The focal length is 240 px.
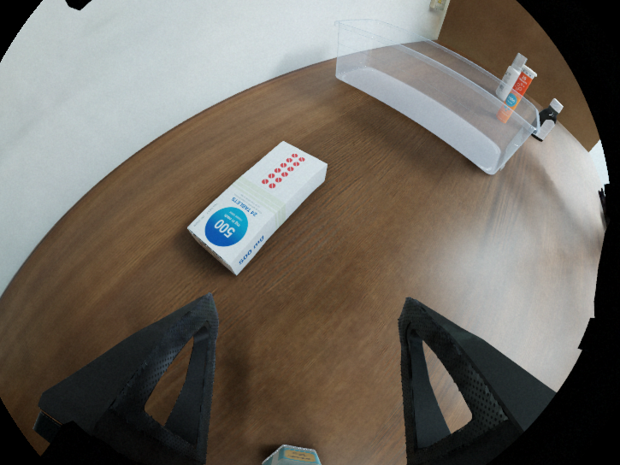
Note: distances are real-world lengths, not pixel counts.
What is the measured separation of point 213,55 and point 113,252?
0.26 metres

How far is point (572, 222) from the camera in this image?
9.78 inches

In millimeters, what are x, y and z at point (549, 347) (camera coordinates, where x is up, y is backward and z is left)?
(-129, -153, -265)

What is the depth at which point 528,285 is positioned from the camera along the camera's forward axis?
190 millimetres

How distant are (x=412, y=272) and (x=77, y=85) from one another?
1.200 ft

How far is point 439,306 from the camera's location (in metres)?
0.18

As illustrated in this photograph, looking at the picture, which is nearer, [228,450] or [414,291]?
[228,450]

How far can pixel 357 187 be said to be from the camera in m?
0.23

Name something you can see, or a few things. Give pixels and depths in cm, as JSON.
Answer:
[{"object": "white medicine box", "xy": [264, 213], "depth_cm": 17.9}, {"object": "clear plastic container", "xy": [462, 107], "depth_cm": 22.9}, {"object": "small container", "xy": [286, 459], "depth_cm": 9.7}]

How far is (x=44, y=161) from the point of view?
138 millimetres

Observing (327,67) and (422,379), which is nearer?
(422,379)

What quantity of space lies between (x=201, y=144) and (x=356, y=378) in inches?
10.86

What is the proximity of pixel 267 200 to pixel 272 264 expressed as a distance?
5.0cm

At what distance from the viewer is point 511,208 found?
0.24 m

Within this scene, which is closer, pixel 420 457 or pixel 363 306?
pixel 420 457

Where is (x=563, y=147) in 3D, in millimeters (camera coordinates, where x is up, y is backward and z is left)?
(242, -394, -728)

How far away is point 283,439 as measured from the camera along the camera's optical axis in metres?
0.12

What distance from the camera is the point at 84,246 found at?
0.578 feet
